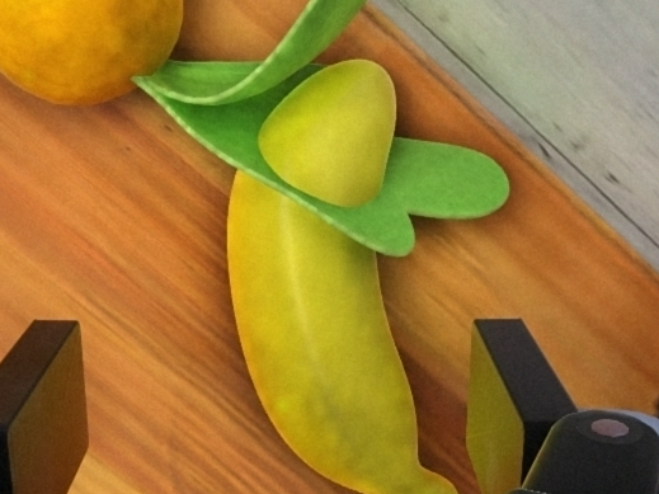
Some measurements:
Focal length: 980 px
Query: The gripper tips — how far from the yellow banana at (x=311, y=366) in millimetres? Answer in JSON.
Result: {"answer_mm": 26}
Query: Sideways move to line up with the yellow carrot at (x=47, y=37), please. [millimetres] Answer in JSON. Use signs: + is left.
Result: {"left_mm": 38}
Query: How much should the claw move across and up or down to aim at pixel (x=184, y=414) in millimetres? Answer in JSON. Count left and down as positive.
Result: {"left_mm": 22, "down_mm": 29}
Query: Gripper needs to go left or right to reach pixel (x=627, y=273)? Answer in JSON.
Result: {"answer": "right"}
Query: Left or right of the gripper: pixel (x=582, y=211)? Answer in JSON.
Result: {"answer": "right"}
